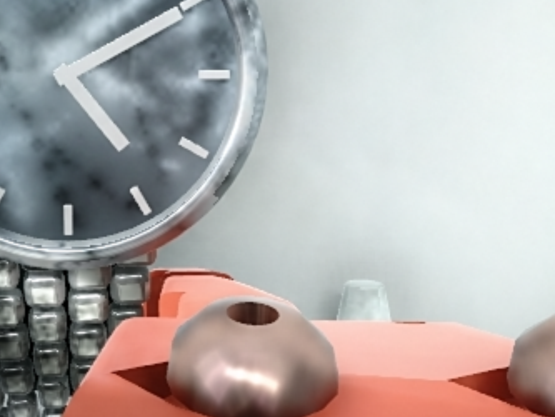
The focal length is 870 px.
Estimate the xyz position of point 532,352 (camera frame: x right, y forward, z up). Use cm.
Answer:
(0.7, 2.5, -0.4)

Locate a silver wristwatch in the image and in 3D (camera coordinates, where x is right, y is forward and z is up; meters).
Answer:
(87, 30), at (-0.018, 0.080, 0.017)

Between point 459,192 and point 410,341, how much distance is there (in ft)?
0.316

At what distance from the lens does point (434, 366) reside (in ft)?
0.092

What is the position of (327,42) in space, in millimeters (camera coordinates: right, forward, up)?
(7, 121, 23)

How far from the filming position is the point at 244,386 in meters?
0.023

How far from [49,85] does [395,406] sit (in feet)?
0.212

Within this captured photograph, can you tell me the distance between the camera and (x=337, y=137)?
0.409 feet

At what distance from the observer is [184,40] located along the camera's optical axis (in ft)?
0.270

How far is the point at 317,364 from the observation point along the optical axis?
0.024 m

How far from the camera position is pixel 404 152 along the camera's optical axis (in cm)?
12.6

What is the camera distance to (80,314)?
0.090 metres

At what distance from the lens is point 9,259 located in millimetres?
84
